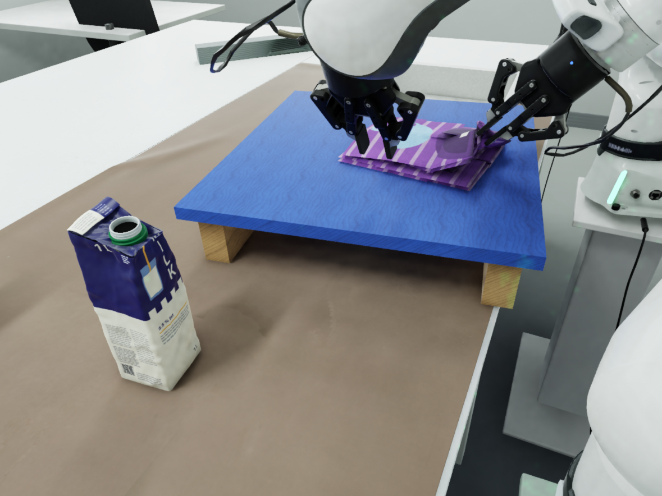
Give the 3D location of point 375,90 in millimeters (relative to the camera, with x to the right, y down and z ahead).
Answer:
(48, -167, 532)

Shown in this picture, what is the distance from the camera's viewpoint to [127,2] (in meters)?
2.128

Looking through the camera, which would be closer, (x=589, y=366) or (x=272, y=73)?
(x=589, y=366)

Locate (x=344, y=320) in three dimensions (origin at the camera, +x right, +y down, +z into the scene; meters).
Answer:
(0.018, 0.093, 0.652)

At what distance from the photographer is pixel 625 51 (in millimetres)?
567

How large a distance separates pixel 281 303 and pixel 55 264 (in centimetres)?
36.8

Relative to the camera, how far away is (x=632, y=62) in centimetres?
58.5

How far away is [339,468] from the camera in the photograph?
487mm

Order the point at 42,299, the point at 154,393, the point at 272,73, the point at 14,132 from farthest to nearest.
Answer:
the point at 272,73
the point at 14,132
the point at 42,299
the point at 154,393

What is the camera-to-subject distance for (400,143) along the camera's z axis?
786 millimetres

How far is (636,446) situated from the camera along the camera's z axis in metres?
0.241

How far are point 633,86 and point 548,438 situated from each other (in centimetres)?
88.9

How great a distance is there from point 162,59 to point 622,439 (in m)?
1.786

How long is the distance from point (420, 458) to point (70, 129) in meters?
1.132

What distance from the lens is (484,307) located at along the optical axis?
0.663m

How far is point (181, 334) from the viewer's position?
22.05 inches

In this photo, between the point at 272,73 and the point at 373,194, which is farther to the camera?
the point at 272,73
